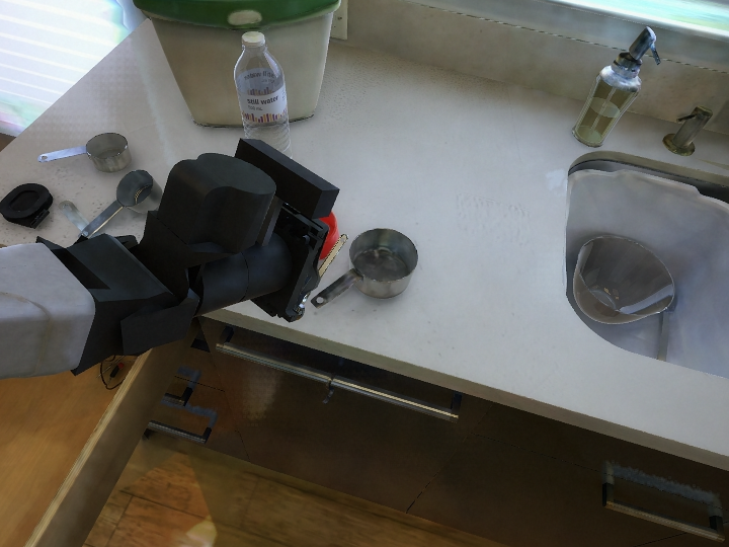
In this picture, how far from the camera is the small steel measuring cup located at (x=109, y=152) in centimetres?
Roughly 75.1 centimetres

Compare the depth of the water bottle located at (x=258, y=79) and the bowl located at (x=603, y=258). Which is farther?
The bowl

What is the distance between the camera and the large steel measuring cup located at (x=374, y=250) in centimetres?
Roughly 68.1 centimetres

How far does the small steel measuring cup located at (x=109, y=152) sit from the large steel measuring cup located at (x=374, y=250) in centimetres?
Roughly 43.0 centimetres

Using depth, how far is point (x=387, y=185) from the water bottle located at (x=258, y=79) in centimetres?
Roughly 24.1 centimetres

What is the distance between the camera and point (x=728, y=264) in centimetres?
Roughly 83.1 centimetres

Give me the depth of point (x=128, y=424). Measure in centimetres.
Roughly 63.0 centimetres

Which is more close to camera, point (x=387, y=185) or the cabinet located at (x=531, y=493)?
Point (x=387, y=185)

